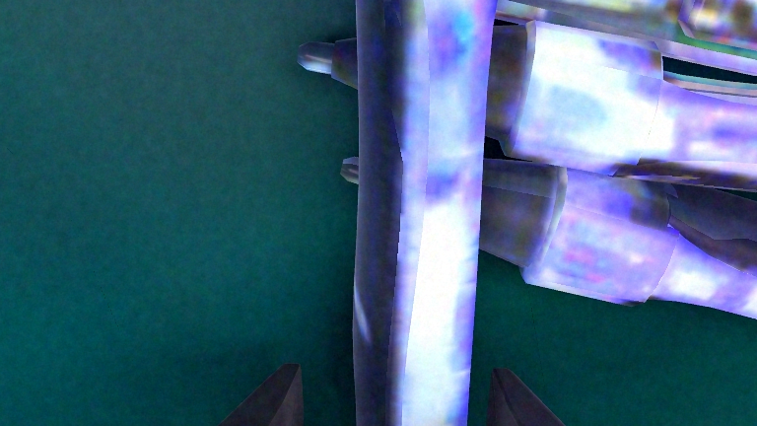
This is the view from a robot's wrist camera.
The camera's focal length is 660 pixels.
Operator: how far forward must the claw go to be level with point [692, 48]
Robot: 7 millimeters
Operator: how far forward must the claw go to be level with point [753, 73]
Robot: 7 millimeters
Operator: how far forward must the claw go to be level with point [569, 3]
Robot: 15 millimeters
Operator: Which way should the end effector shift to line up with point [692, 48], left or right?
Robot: right
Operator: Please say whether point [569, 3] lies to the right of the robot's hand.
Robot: yes
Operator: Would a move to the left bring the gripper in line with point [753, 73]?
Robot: no
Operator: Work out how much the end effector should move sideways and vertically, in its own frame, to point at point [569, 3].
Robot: 25 millimeters to the right / 64 millimeters up
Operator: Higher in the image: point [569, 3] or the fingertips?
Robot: point [569, 3]
